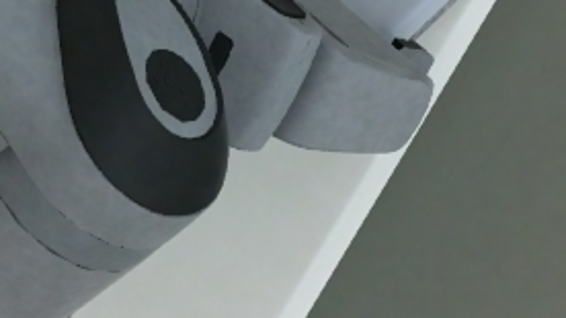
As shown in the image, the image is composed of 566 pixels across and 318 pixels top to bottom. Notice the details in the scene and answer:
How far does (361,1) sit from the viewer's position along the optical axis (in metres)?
1.234

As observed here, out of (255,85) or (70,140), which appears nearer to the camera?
(70,140)

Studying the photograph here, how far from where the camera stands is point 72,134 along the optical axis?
98.3cm

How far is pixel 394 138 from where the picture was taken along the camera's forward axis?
1131 millimetres

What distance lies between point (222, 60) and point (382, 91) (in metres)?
0.075

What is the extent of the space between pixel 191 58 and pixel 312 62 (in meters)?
0.086

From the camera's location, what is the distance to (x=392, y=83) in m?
1.108

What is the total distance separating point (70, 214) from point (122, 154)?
1.35 inches

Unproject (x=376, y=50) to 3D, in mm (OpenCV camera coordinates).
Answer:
(42, -49, 1134)

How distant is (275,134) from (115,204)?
0.135 m

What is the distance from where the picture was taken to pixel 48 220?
1.001 m

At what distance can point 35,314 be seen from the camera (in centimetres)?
104.5

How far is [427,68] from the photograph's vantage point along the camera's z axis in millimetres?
1199

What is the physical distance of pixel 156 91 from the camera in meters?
0.998

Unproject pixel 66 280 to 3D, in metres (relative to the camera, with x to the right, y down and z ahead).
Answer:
(-0.088, 0.049, 1.025)

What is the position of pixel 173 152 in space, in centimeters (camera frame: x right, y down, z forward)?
(-4.3, -0.2, 99.4)

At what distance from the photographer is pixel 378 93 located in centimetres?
110.7

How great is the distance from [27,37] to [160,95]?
2.26 inches

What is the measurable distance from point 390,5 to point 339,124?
138 mm
